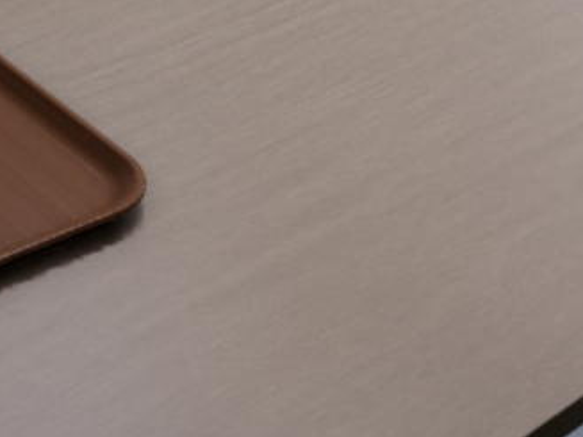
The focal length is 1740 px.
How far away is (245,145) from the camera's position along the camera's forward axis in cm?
101.0

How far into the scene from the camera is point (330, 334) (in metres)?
0.880

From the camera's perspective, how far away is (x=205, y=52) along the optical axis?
1.090 m

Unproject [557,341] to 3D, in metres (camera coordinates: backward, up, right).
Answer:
(-0.897, -0.062, 0.132)

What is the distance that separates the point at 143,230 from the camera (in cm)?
93.2

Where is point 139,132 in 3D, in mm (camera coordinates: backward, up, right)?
(-1008, 50, -88)

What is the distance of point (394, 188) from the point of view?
0.992 metres

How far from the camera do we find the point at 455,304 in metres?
0.912

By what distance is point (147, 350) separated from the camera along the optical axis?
2.797 feet

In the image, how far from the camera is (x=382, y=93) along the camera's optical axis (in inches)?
42.24

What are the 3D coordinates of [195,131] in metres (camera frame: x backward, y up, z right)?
(-1.016, 0.051, -0.056)

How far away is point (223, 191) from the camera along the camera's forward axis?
97.0 cm

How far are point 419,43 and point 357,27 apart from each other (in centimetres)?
4.2
